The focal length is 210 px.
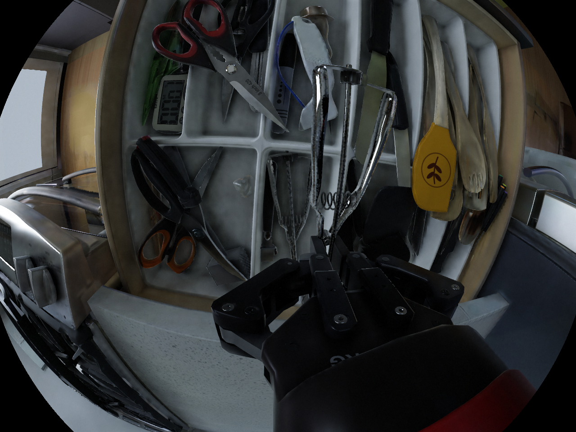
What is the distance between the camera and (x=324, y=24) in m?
0.18

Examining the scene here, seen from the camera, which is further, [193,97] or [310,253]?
[193,97]

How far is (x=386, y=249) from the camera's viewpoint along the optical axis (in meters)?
0.30

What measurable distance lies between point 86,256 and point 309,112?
34.6 centimetres

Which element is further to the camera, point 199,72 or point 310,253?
point 199,72

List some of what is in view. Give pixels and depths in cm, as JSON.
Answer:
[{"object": "black handled scissors", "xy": [252, 29], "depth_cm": 18.0}, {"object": "open drawer", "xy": [113, 148], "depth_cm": 19.2}, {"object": "yellow spatula", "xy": [429, 190], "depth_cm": 22.0}, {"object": "metal scoop", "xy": [376, 144], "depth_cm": 13.6}, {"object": "wooden utensil", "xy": [468, 150], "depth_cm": 20.2}]

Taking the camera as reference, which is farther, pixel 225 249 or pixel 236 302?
pixel 225 249

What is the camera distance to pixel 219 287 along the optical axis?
0.31 meters

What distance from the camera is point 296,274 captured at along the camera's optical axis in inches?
4.58

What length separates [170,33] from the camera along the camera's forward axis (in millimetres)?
190

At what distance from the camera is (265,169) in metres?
0.25

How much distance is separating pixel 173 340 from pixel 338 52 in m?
0.41

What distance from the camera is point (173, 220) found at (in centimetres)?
24.0

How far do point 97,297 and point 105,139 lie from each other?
0.20 m

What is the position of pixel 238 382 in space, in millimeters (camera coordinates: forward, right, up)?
(211, -65, -221)

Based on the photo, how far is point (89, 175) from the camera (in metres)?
0.70

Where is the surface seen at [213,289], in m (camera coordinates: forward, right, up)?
(0.301, -0.118, -0.115)

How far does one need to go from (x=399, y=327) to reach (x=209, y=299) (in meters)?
0.29
